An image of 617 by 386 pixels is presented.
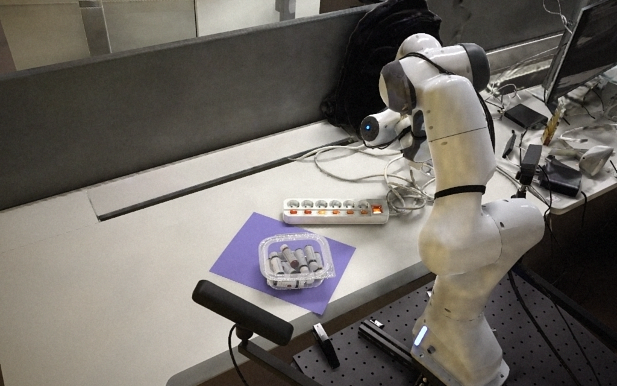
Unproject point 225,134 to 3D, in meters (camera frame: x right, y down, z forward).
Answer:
(-0.285, -0.201, 1.829)

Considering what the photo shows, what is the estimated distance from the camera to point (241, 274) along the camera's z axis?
142.8cm

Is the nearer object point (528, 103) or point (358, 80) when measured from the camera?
point (358, 80)

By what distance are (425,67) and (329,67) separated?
912 mm

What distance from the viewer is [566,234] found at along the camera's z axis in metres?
2.69

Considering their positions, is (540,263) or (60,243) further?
(540,263)

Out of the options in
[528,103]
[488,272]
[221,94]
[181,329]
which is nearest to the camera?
[488,272]

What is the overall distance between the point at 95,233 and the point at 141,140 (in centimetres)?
32.8

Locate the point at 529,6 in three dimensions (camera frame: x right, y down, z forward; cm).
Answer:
(94.5, -79.6, 228.6)

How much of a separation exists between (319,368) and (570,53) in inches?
57.50

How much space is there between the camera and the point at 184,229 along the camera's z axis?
1544 mm

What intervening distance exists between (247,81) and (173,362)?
0.92 metres

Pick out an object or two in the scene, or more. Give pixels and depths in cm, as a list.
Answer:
- tangled cables (419, 196): 167.9 cm
- white power strip (343, 216): 157.6 cm
- black power brick (523, 114): 209.5 cm
- clear plastic container (302, 261): 138.9 cm

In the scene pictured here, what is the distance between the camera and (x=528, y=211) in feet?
3.23

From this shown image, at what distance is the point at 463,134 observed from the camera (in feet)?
3.09

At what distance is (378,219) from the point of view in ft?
5.22

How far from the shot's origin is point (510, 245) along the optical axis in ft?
3.16

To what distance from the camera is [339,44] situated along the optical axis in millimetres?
1863
